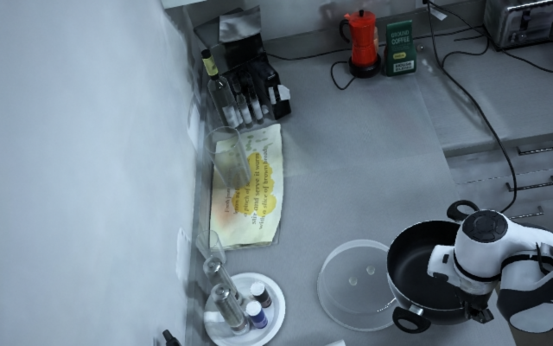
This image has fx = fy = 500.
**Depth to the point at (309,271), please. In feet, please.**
5 ft

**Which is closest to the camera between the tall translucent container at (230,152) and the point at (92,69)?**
The point at (92,69)

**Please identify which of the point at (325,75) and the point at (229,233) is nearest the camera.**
The point at (229,233)

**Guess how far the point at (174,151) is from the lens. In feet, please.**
5 ft

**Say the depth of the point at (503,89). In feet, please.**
6 ft

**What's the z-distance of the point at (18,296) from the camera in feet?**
2 ft

